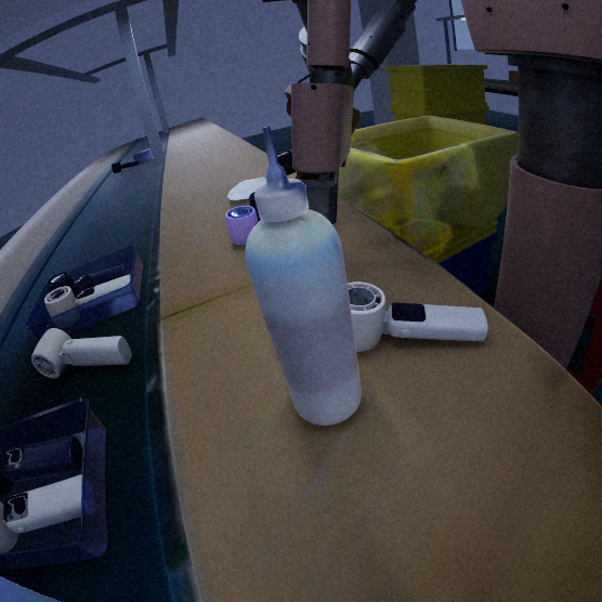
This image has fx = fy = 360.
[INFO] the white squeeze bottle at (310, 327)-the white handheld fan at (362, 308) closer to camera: white squeeze bottle
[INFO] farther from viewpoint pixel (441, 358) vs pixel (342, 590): pixel (441, 358)
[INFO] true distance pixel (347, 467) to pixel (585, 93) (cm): 46.4
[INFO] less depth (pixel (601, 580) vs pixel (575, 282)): pixel (601, 580)
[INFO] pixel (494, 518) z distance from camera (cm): 20.0
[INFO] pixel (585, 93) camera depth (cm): 26.1
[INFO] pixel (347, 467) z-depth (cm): 26.7
